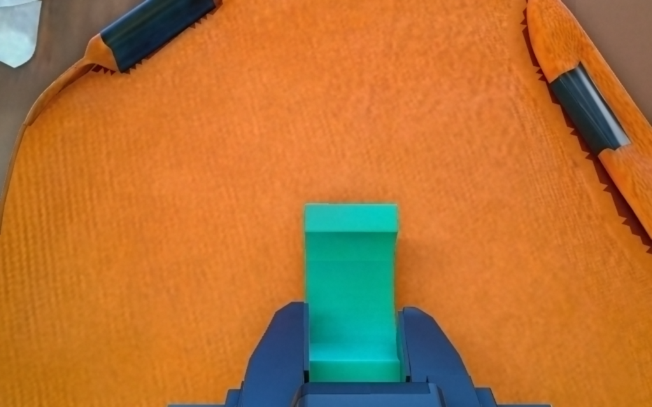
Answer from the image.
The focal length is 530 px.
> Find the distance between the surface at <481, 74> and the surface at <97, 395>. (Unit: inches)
7.7 inches
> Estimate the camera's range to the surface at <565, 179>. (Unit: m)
0.212 meters
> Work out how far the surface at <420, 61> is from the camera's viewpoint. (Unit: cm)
22.4 centimeters
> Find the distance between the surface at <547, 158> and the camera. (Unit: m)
0.214 meters
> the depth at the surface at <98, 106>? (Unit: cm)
22.0 centimeters
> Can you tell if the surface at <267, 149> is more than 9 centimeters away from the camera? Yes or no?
Yes
